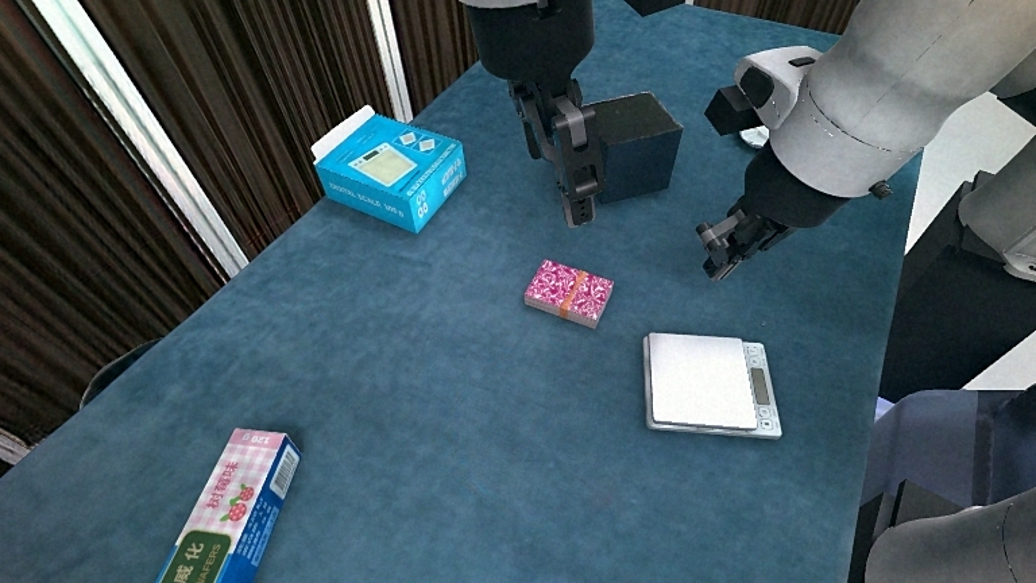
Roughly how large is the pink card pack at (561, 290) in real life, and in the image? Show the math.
Actual span ~ 8.9 cm
Opposite edges: (533, 280), (605, 306)
Span in the image = sqrt((605 - 533)**2 + (306 - 280)**2) = 77 px
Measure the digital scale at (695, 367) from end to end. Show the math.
Actual span ~ 12.7 cm
Opposite edges: (643, 381), (772, 389)
Span in the image = sqrt((772 - 643)**2 + (389 - 381)**2) = 129 px
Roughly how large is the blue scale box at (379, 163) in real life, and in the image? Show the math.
Actual span ~ 18.6 cm
Opposite edges: (319, 139), (450, 192)
Span in the image = sqrt((450 - 319)**2 + (192 - 139)**2) = 141 px
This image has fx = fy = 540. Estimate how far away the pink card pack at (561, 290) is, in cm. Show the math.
Distance from the camera = focal length * actual span / span in the image = 540 * 8.9 / 77 = 62.4 cm
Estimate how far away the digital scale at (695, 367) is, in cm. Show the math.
Distance from the camera = focal length * actual span / span in the image = 540 * 12.7 / 129 = 53.2 cm
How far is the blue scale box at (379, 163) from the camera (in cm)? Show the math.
Distance from the camera = focal length * actual span / span in the image = 540 * 18.6 / 141 = 71.2 cm
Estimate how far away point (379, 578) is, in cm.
45.4
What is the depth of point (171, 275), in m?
1.027
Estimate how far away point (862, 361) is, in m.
0.565
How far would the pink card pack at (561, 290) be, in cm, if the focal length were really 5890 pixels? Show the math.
Distance from the camera = focal length * actual span / span in the image = 5890 * 8.9 / 77 = 680.8 cm
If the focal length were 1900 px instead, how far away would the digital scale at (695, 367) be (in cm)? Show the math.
Distance from the camera = focal length * actual span / span in the image = 1900 * 12.7 / 129 = 187.1 cm
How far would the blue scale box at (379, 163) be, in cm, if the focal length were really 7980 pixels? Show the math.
Distance from the camera = focal length * actual span / span in the image = 7980 * 18.6 / 141 = 1052.7 cm
